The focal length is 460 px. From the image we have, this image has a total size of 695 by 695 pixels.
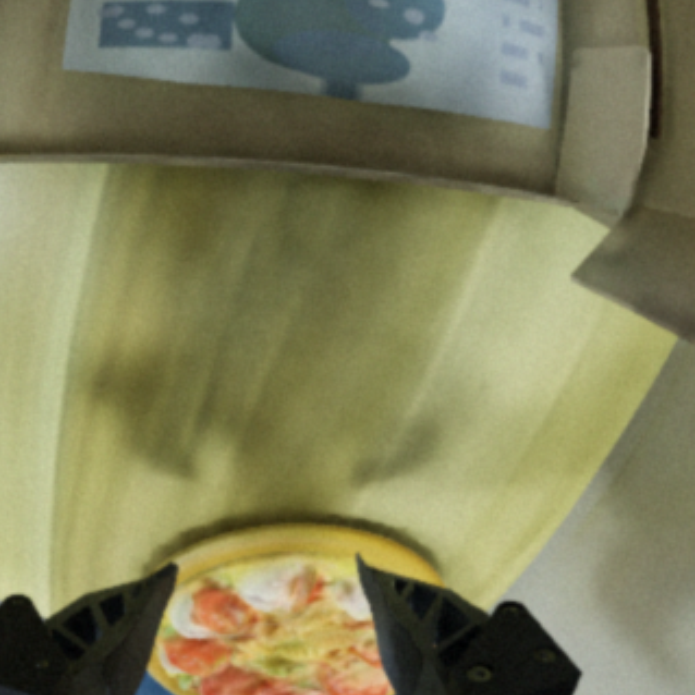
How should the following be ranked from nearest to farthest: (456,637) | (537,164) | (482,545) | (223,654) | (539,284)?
(456,637)
(537,164)
(539,284)
(223,654)
(482,545)

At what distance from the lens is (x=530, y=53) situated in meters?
0.129

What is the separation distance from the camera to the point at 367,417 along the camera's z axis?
18.3 cm

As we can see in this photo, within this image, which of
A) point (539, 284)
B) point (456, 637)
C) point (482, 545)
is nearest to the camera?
point (456, 637)

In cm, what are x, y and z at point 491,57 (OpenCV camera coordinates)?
(5.3, -9.5, 12.9)

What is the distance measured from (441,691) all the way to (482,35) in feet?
0.609

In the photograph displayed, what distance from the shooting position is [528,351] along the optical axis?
0.590 feet

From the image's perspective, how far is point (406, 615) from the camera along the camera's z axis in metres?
0.111

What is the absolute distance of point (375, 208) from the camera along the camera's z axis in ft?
0.492

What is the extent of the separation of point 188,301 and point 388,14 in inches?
4.79

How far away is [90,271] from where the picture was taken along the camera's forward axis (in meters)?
0.147

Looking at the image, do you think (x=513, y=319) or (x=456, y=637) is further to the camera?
(x=513, y=319)

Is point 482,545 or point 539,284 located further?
point 482,545

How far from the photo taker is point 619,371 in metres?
0.192

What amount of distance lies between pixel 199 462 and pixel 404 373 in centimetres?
9.3

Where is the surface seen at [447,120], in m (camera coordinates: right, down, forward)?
(0.036, -0.074, 0.138)

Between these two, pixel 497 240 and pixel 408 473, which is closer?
pixel 497 240

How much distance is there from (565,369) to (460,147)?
105 millimetres

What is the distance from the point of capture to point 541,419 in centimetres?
19.5

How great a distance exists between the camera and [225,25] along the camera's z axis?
0.115m

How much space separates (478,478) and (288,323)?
0.381 feet

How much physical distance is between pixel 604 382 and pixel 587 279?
0.122m

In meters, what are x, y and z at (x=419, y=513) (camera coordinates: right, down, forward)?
(0.036, 0.079, 0.209)
